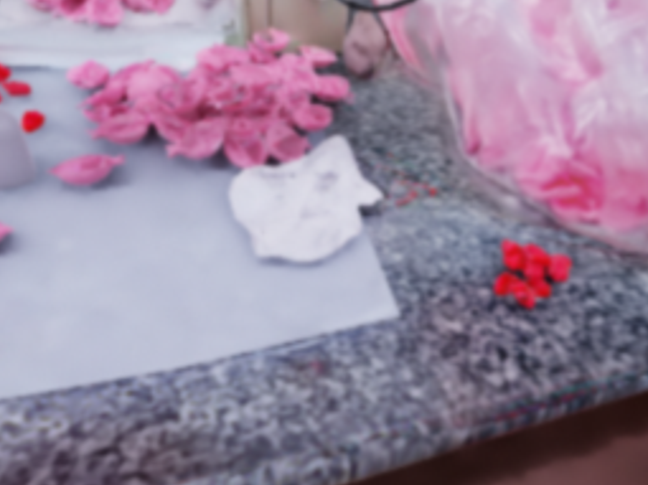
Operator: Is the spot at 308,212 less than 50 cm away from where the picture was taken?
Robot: Yes
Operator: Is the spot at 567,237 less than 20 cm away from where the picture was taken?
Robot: No
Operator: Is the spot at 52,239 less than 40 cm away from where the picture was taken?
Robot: Yes
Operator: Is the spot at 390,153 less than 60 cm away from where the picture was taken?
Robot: Yes
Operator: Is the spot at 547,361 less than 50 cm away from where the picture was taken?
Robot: Yes
